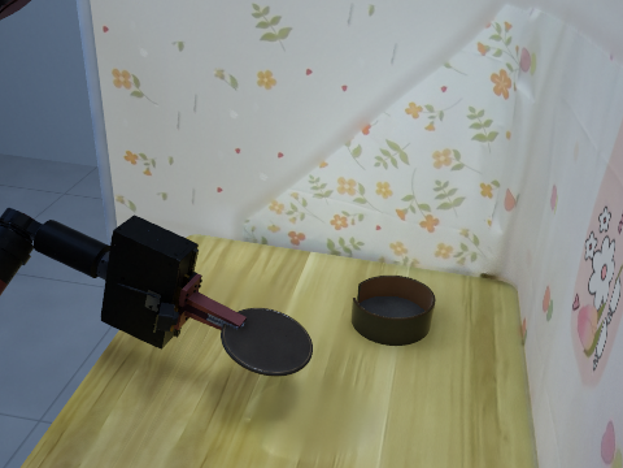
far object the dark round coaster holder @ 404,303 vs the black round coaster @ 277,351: dark round coaster holder
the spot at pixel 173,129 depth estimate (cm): 108.6
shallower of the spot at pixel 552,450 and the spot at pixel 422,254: spot at pixel 552,450
